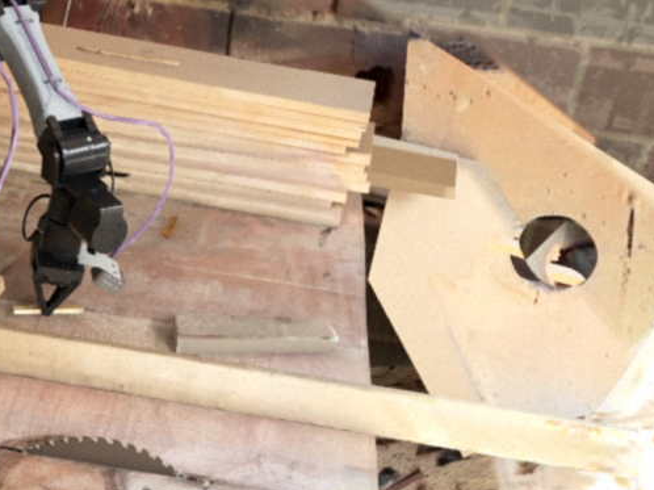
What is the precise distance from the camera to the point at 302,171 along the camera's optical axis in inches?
79.57

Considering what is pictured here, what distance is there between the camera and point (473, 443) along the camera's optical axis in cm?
151.2

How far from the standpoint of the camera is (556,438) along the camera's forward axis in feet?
4.921

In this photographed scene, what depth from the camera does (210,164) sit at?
202.5 cm

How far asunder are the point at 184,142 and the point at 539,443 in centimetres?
84.7

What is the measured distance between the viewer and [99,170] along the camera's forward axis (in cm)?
154.7

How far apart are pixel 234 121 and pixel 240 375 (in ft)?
2.038

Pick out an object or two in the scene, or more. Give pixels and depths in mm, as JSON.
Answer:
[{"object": "long wooden strip", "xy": [401, 422], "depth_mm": 1503}, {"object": "wooden board", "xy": [121, 82], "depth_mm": 1945}]

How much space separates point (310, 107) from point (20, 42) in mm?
557

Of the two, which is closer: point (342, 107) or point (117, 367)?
point (117, 367)

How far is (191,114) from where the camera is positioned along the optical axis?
6.471ft

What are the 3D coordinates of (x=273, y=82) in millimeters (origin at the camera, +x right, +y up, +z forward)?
(-92, 277, 1984)

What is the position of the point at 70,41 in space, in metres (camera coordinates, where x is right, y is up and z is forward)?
(-0.450, 0.356, 2.014)

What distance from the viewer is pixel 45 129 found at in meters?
1.496

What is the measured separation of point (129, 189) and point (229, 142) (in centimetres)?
19.8

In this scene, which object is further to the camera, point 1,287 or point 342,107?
point 342,107

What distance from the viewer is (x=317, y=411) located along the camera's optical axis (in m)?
1.502

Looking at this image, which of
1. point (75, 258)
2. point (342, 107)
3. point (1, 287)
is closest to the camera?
point (1, 287)
